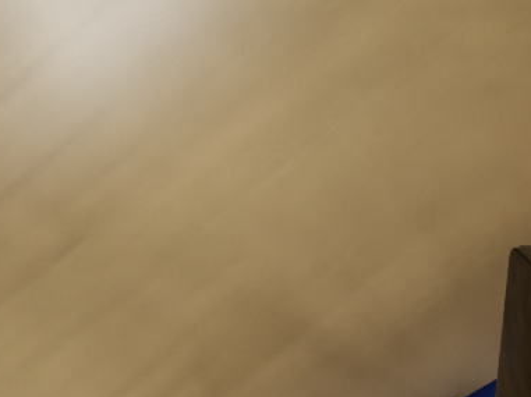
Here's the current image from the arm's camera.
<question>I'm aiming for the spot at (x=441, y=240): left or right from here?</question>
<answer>Right!</answer>
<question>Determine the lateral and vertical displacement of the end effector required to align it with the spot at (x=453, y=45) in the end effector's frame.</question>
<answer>Roughly 5.4 centimeters to the right and 2.6 centimeters up.</answer>
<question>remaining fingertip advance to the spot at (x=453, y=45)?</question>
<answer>Close to 9.2 centimeters.</answer>
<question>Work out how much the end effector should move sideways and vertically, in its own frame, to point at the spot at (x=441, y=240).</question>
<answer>The sideways and vertical offset from the gripper's axis to the spot at (x=441, y=240) is 5.4 centimeters to the right and 1.4 centimeters down.</answer>
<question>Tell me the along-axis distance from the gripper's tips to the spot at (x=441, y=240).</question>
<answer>The spot at (x=441, y=240): 9.1 centimeters.</answer>
